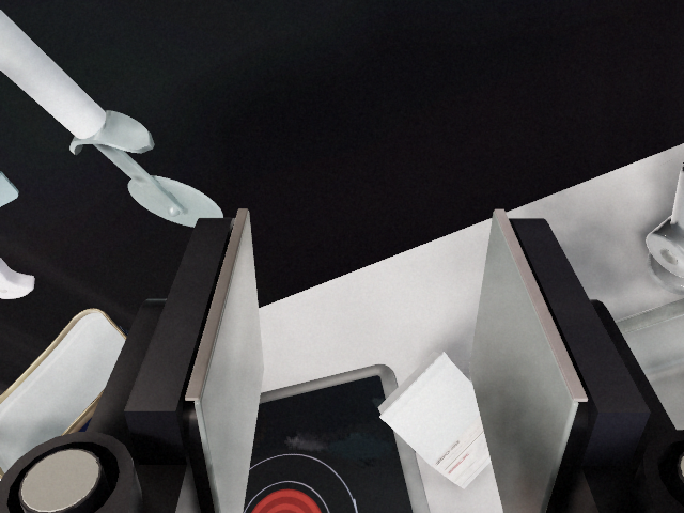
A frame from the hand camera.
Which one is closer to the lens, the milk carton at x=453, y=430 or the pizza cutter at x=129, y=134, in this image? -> It looks like the pizza cutter is nearer.
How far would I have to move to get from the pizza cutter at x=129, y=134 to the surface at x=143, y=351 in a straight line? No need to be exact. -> ~6 inches
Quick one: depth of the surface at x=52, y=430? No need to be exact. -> Its depth is about 16 inches.
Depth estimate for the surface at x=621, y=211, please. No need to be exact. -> That's 15 inches.
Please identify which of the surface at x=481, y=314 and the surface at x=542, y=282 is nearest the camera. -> The nearer one is the surface at x=542, y=282.
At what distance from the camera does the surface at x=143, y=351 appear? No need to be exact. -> It's about 3 inches away.
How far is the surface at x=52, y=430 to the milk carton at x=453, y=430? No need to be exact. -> Estimated: 11 inches.
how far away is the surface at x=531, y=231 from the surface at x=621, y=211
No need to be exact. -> 12 inches or so.
